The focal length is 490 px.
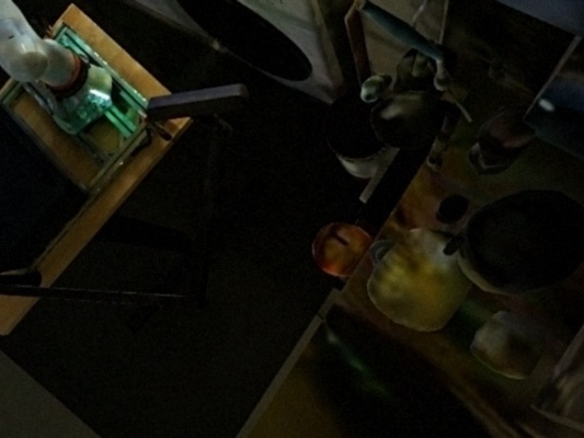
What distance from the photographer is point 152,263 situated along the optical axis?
2.298 metres

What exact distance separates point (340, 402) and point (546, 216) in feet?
2.042

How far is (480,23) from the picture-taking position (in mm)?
1011

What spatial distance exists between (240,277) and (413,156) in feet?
3.913

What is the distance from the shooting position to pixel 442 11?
100.7cm

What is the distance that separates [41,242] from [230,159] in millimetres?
1022

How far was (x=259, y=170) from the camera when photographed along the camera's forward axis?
2229 mm

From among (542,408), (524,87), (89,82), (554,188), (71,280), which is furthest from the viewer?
(71,280)

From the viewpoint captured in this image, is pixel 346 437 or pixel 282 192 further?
pixel 282 192

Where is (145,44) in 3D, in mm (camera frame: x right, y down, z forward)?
(-730, -869, 2425)

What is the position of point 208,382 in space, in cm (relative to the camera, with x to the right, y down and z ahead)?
(-37.1, 72.8, 218.1)

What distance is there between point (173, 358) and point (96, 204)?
1008 mm

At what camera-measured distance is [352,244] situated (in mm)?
1189

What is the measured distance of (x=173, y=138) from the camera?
146.8cm

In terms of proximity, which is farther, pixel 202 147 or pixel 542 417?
pixel 202 147

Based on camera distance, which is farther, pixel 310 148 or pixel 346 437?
pixel 310 148

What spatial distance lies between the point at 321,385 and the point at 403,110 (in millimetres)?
639

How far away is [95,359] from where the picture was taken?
91.09 inches

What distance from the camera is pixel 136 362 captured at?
226.6cm

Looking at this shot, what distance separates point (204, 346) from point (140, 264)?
49.4 cm

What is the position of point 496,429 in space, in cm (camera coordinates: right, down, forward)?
(42.9, 44.3, 105.9)

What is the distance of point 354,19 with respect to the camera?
122.1cm

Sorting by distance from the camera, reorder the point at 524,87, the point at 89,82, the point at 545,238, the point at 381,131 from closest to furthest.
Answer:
the point at 545,238 < the point at 381,131 < the point at 524,87 < the point at 89,82
